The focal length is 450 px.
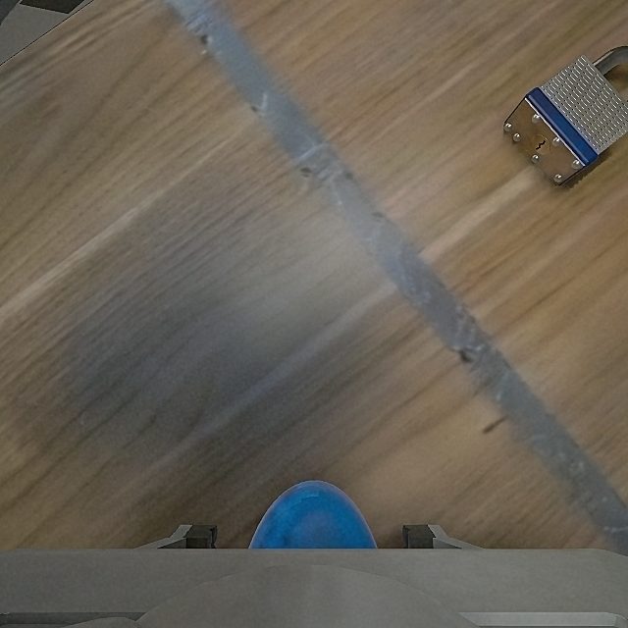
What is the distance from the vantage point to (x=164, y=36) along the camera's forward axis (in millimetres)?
237

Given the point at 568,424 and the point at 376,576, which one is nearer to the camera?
the point at 376,576

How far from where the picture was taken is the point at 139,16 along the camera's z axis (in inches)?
9.37

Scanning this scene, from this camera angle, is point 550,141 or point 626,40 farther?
point 626,40

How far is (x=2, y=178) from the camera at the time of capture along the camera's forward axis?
22.8cm

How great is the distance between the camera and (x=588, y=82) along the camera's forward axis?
0.208 meters

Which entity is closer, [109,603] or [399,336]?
[109,603]

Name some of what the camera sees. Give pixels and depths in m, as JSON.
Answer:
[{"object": "padlock", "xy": [579, 123], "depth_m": 0.206}]

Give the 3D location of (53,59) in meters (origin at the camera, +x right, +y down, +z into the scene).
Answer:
(-0.137, -0.134, 0.235)

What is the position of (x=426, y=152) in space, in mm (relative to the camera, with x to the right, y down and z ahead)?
(58, -83, 230)

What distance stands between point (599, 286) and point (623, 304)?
1.5 cm

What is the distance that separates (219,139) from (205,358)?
0.112 meters

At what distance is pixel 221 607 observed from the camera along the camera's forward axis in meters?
0.059

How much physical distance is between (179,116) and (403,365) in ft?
0.562

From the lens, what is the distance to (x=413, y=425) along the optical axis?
0.214 meters

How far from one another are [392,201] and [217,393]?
129 mm

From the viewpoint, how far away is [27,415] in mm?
214

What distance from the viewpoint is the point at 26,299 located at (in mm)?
221
